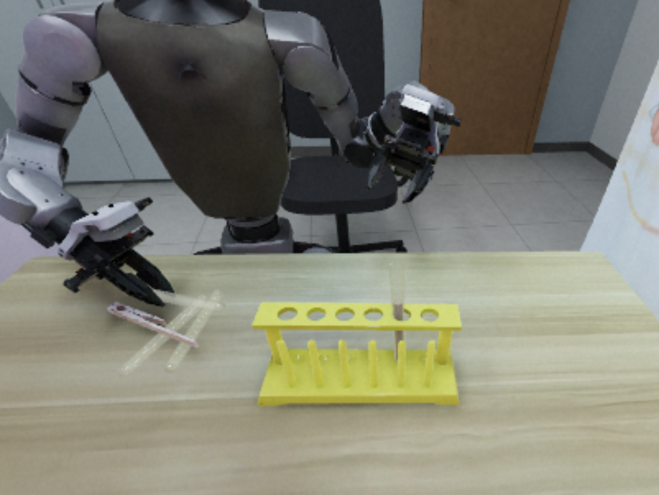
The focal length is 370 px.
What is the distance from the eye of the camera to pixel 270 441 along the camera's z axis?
0.395m

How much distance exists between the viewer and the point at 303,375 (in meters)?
0.446

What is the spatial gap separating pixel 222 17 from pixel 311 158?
128.3 centimetres

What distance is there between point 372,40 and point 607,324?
1.500 meters

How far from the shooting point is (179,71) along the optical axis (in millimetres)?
575

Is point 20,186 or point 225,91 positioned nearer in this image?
point 20,186

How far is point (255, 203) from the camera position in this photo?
2.343 feet

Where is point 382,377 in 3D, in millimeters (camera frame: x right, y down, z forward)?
(69, 161, 427)

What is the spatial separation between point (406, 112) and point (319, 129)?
132.0 cm

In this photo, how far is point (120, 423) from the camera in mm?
445

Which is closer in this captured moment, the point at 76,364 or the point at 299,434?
the point at 299,434

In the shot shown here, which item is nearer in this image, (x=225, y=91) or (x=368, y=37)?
(x=225, y=91)

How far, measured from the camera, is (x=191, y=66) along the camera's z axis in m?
0.572

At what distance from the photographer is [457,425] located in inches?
14.63

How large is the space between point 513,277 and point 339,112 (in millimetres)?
391

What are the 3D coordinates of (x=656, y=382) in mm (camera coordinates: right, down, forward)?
(421, 171, 372)

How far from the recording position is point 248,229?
0.773 m
